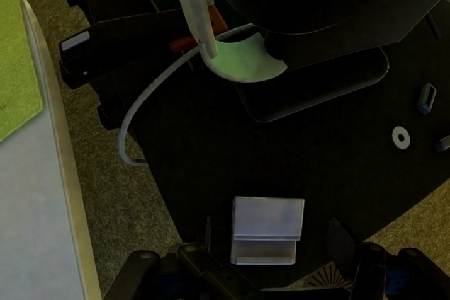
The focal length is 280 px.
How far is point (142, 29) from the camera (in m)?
0.159
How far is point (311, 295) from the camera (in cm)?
9.2
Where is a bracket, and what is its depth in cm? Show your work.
Location: (265, 219)
Opposite edges: (231, 230), (301, 232)
Apparent size = √((301 - 231)² + (232 - 230)²) = 70 px
Actual size ≈ 4.4 cm
Depth = focal length × actual size / apparent size = 280 × 4.4 / 70 = 17.6 cm
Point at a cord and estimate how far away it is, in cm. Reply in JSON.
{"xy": [180, 62], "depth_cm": 17.5}
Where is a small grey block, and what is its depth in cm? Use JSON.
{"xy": [424, 98], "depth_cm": 19.0}
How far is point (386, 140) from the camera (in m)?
0.196
